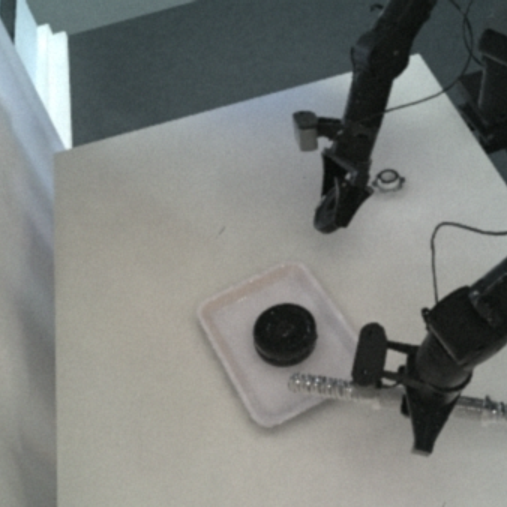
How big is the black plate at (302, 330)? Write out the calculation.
True size ≈ 9.5 cm
Edges: (253, 339), (316, 323)
Size in the image = √((316 - 253)² + (339 - 323)²) = 65 px
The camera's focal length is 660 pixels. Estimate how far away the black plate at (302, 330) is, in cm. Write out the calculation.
Distance = focal length × true size / size in the image = 660 × 9.5 / 65 = 96.5 cm
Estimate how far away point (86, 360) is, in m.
1.051
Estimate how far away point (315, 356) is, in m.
0.983
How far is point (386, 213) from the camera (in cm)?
113.6
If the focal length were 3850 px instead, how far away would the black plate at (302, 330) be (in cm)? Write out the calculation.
Distance = focal length × true size / size in the image = 3850 × 9.5 / 65 = 562.7 cm
